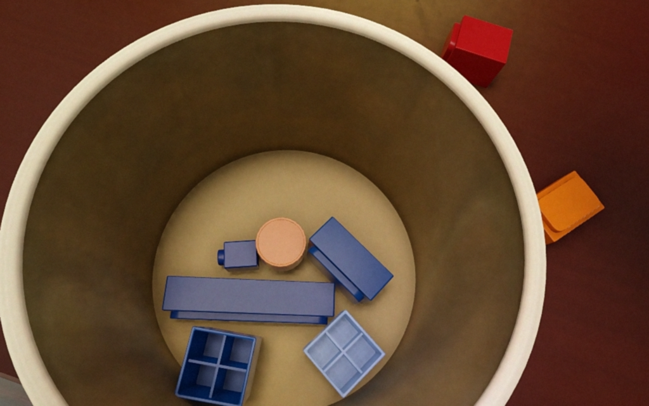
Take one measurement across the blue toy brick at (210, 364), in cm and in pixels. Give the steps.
Physical size ≈ 3.8 cm
Edges: (183, 359), (254, 374)
Apparent size = √((254 − 183)² + (374 − 359)²) = 73 px
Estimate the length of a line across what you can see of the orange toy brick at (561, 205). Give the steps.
Physical size ≈ 3.2 cm
Edges: (548, 186), (576, 227)
Apparent size = √((576 − 548)² + (227 − 186)²) = 50 px
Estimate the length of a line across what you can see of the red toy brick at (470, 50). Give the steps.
Physical size ≈ 4.9 cm
Edges: (444, 42), (506, 61)
Apparent size = √((506 − 444)² + (61 − 42)²) = 65 px
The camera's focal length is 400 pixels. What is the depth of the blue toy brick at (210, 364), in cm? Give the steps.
Distance from the camera = focal length × physical size ÷ apparent size = 400 × 3.8 ÷ 73 = 20.8 cm
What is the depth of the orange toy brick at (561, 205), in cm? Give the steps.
Distance from the camera = focal length × physical size ÷ apparent size = 400 × 3.2 ÷ 50 = 25.6 cm
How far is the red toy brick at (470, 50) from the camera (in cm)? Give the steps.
Distance from the camera = focal length × physical size ÷ apparent size = 400 × 4.9 ÷ 65 = 30.2 cm
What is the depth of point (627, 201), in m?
0.296
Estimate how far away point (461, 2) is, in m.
0.342
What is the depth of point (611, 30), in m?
0.345
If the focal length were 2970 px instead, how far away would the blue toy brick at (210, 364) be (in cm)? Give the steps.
Distance from the camera = focal length × physical size ÷ apparent size = 2970 × 3.8 ÷ 73 = 154.6 cm
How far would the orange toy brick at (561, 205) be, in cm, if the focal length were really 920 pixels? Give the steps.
Distance from the camera = focal length × physical size ÷ apparent size = 920 × 3.2 ÷ 50 = 58.9 cm
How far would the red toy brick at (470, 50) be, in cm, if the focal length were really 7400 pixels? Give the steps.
Distance from the camera = focal length × physical size ÷ apparent size = 7400 × 4.9 ÷ 65 = 557.8 cm
